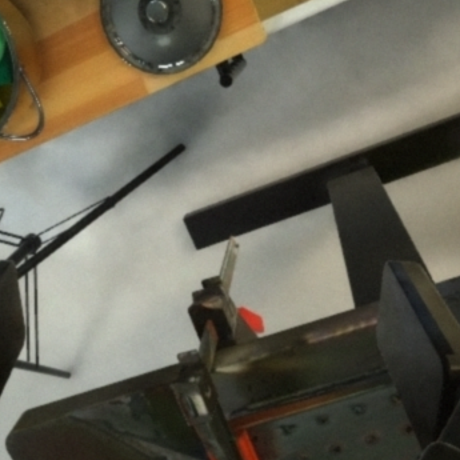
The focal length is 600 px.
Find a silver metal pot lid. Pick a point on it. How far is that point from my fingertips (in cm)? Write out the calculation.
Where the fingertips would meet: pixel (200, 279), depth ≈ 14.5 cm
Silver metal pot lid: pixel (183, 20), depth ≈ 47.5 cm
Ahead = object depth - fingertip depth = 47.5 - 14.5 = 33.0 cm
Right of the fingertips ≈ -1.8 cm
Down from the fingertips ≈ -16.6 cm
Distance = √(ahead² + right² + down²) = √(33.0² + (-1.8)² + (-16.6)²) = 37.0 cm
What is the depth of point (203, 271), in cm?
118.1
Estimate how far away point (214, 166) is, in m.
1.111
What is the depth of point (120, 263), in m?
1.200
